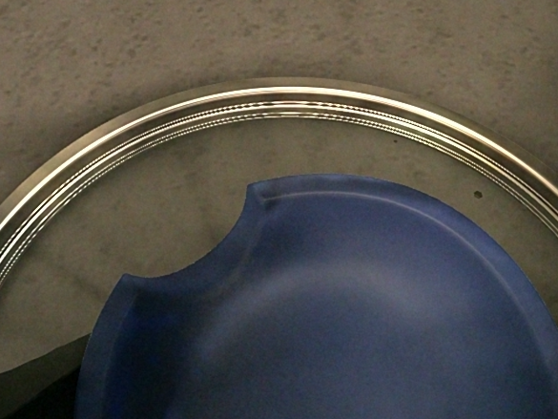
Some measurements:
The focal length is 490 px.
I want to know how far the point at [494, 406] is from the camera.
~6.4 centimeters.

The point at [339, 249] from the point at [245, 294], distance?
~1.5 centimeters.

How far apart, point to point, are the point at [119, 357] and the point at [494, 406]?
~4.9 centimeters.

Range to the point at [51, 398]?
~5.4 centimeters.

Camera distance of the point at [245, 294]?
~7.1 centimeters.

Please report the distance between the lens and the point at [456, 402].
~6.6 centimeters.

